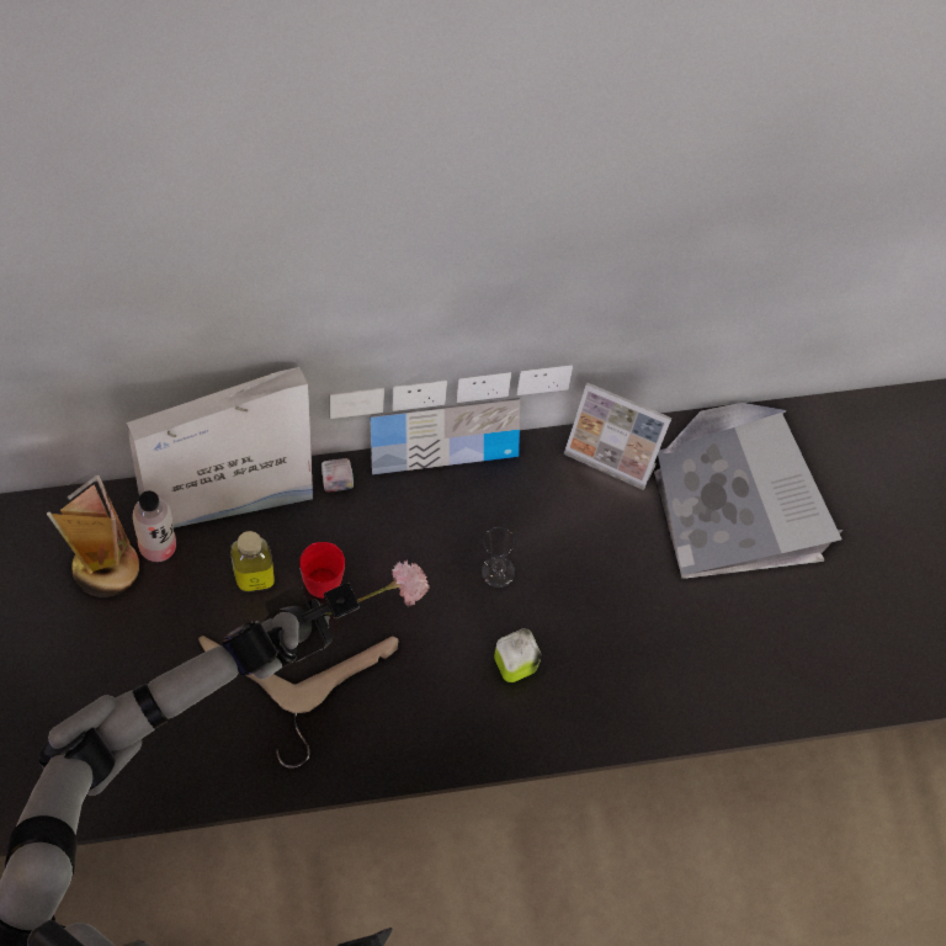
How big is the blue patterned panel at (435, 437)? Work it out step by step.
Actual size ≈ 24.9 cm
Endpoints: (370, 445), (519, 427)
Size in pixels = sqrt((519 - 370)^2 + (445 - 427)^2) = 150 px
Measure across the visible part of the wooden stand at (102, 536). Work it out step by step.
Actual size ≈ 9.3 cm
Endpoints: (72, 551), (123, 527)
Size in pixels = sqrt((123 - 72)^2 + (551 - 527)^2) = 56 px
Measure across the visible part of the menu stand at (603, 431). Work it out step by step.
Actual size ≈ 14.8 cm
Endpoints: (575, 419), (657, 454)
Size in pixels = sqrt((657 - 575)^2 + (454 - 419)^2) = 89 px
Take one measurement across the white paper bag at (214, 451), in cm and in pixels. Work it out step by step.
Actual size ≈ 27.8 cm
Endpoints: (134, 468), (310, 432)
Size in pixels = sqrt((310 - 134)^2 + (468 - 432)^2) = 180 px
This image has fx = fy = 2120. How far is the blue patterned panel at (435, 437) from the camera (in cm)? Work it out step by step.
Depth = focal length * actual size / size in pixels = 2120 * 24.9 / 150 = 351.9 cm
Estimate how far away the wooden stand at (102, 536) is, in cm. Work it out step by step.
Depth = focal length * actual size / size in pixels = 2120 * 9.3 / 56 = 352.1 cm
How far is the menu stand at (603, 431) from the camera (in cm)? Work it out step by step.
Depth = focal length * actual size / size in pixels = 2120 * 14.8 / 89 = 352.5 cm
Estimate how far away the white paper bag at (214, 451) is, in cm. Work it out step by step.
Depth = focal length * actual size / size in pixels = 2120 * 27.8 / 180 = 327.4 cm
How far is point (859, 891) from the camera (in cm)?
412.7
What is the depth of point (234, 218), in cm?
282.0
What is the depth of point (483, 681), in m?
3.420
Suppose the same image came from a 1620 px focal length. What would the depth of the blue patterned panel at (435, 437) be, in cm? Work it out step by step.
Depth = focal length * actual size / size in pixels = 1620 * 24.9 / 150 = 268.9 cm
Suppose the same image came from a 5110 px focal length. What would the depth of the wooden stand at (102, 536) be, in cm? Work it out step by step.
Depth = focal length * actual size / size in pixels = 5110 * 9.3 / 56 = 848.6 cm
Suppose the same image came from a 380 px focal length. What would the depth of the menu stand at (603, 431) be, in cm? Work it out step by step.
Depth = focal length * actual size / size in pixels = 380 * 14.8 / 89 = 63.2 cm
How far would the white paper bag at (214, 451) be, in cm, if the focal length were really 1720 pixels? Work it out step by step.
Depth = focal length * actual size / size in pixels = 1720 * 27.8 / 180 = 265.6 cm
